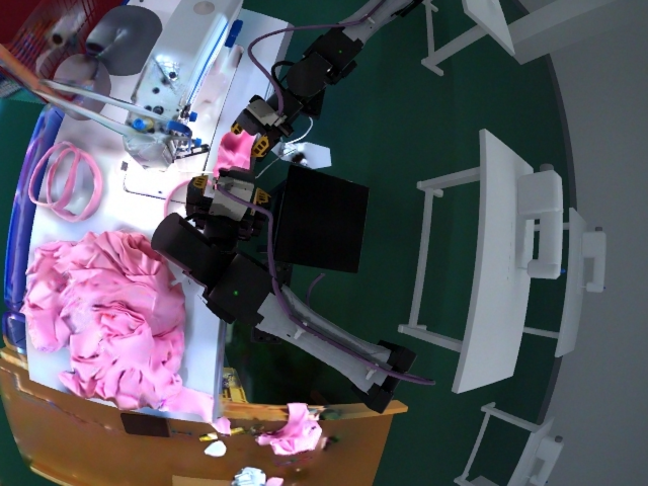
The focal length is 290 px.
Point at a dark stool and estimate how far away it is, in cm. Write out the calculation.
Position in the image: (314, 214)
Endpoints: (307, 266), (322, 172)
Span in pixels = √((322 - 307)² + (266 - 172)²) = 95 px
Actual span ≈ 36.7 cm
Distance = focal length · actual span / span in pixels = 290 · 36.7 / 95 = 112.0 cm
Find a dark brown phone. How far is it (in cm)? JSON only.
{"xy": [145, 426], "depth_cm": 61.3}
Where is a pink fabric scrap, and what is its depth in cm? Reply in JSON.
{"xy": [183, 402], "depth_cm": 59.4}
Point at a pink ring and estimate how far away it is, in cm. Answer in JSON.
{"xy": [63, 203], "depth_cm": 45.0}
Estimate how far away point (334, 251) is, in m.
1.11
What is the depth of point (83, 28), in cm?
46.0
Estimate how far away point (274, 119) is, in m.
0.40
